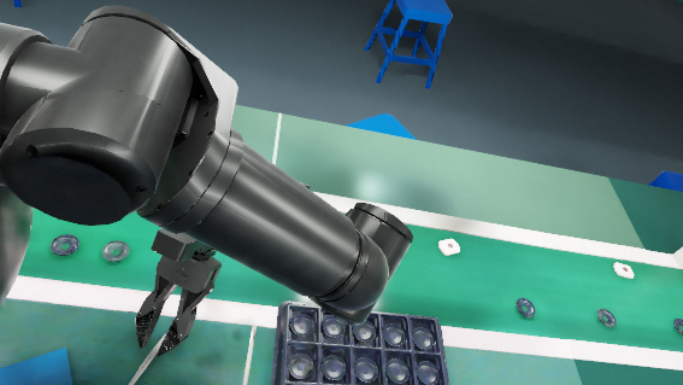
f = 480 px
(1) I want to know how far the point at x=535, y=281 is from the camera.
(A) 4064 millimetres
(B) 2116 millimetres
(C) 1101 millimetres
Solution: (C) 1101 millimetres
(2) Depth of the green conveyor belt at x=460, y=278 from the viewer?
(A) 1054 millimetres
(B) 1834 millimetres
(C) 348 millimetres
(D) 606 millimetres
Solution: (A) 1054 millimetres
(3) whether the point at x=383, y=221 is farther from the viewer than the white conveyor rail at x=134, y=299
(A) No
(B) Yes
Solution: (A) No
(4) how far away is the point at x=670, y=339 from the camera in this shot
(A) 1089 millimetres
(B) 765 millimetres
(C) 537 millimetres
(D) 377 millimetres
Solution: (A) 1089 millimetres
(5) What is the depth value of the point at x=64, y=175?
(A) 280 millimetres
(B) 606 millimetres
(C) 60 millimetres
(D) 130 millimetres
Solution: (A) 280 millimetres
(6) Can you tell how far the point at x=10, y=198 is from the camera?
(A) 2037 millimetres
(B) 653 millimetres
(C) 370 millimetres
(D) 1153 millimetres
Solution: (C) 370 millimetres
